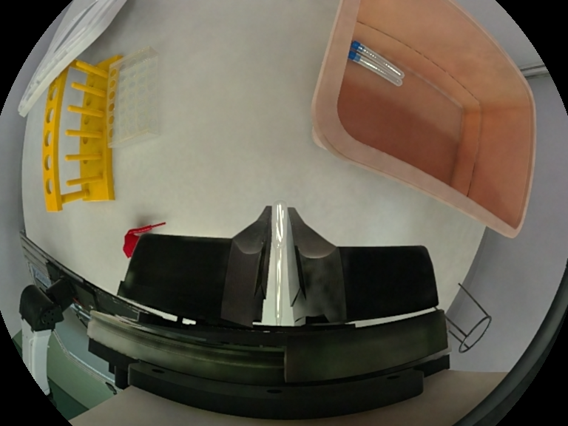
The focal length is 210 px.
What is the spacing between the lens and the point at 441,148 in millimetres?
246

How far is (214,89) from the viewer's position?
220mm

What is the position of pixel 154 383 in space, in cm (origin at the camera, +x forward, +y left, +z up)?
(1.9, 1.9, -2.6)

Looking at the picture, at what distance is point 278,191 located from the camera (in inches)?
10.06

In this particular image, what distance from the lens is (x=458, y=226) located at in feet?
0.94

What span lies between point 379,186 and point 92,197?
43.3 centimetres

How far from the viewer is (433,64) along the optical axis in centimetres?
18.0

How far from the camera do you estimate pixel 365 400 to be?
0.02 metres

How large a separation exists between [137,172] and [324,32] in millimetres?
328

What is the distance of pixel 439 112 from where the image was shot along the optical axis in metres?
0.23

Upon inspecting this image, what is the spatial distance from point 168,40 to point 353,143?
0.31 m

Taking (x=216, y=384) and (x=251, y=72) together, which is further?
(x=251, y=72)

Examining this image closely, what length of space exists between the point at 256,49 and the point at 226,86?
2.62 inches

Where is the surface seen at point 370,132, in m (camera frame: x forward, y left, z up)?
(0.238, -0.112, 0.105)

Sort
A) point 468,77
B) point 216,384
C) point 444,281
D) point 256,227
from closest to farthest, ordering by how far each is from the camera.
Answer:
point 216,384 → point 256,227 → point 468,77 → point 444,281

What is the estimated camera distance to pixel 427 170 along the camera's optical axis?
254 mm

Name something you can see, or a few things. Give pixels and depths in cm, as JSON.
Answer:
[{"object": "yellow test tube rack", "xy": [97, 163], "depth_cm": 21.5}, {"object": "black ring", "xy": [481, 308], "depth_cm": 23.5}, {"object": "clear test tube", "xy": [387, 76], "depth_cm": 21.1}, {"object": "clear plastic tube rack", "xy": [127, 64], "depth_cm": 16.9}]

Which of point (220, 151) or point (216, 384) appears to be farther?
point (220, 151)
